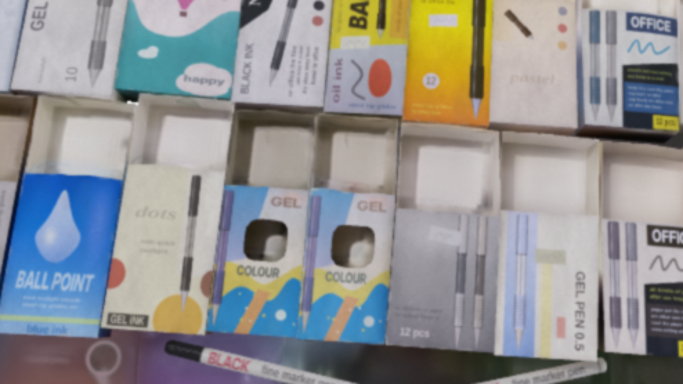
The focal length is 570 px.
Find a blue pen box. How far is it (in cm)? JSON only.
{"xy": [85, 205], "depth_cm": 38.1}
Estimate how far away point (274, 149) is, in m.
0.41
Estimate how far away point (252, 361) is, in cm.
37.8
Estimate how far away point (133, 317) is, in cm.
36.8
